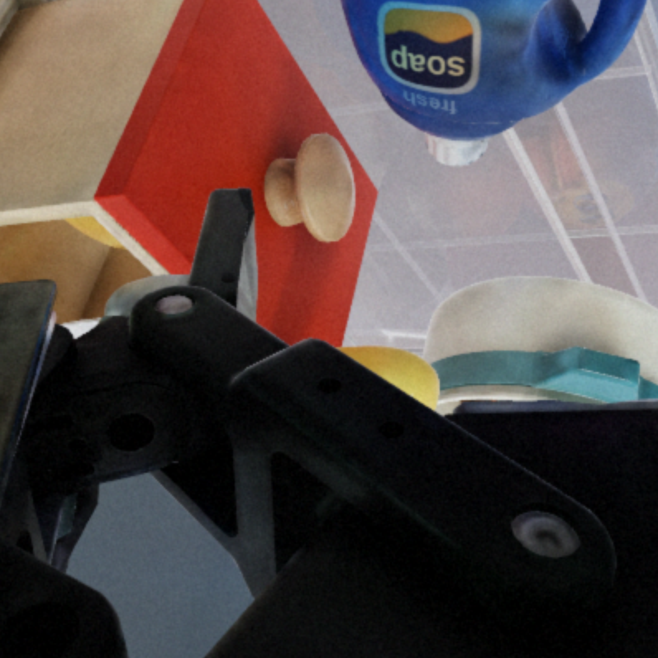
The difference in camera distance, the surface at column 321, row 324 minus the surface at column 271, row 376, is 8 in.
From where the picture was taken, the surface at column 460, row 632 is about 3 in away.
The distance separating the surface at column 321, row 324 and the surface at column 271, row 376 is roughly 8 in.
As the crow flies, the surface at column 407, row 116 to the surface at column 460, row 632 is 7 in.
